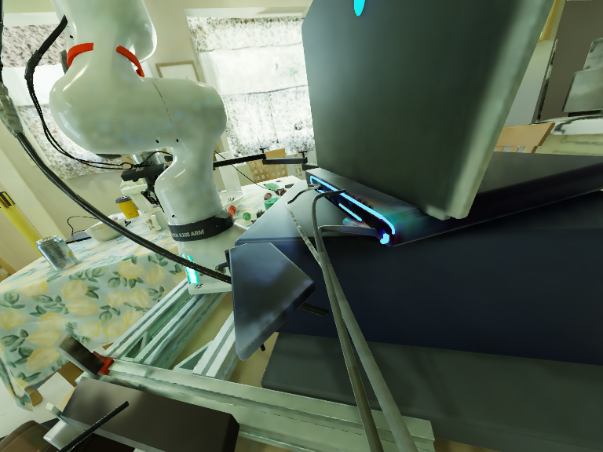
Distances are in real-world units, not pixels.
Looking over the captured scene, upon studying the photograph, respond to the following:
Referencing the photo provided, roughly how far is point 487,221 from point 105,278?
1061mm

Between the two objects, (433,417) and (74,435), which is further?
(74,435)

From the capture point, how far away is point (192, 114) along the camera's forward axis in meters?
0.36

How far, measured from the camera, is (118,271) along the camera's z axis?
0.75m

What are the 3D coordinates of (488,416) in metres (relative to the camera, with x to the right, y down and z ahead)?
(0.181, 0.184, 0.200)

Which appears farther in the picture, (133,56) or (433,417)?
(133,56)

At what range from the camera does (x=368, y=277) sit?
23.0 cm

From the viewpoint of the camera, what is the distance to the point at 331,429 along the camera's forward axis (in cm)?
21.4

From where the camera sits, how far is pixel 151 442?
0.730 feet

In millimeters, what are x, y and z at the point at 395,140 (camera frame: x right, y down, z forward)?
(85, -78, 188)

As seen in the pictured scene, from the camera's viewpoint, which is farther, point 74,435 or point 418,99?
point 74,435

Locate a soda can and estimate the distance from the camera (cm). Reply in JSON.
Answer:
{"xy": [67, 260], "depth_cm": 75.5}

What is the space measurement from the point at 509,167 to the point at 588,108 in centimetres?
141.6

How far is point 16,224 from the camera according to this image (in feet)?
4.64

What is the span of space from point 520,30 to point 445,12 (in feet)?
0.16

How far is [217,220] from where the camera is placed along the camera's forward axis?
0.42 m

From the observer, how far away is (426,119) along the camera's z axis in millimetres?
150

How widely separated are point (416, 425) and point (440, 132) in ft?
0.89
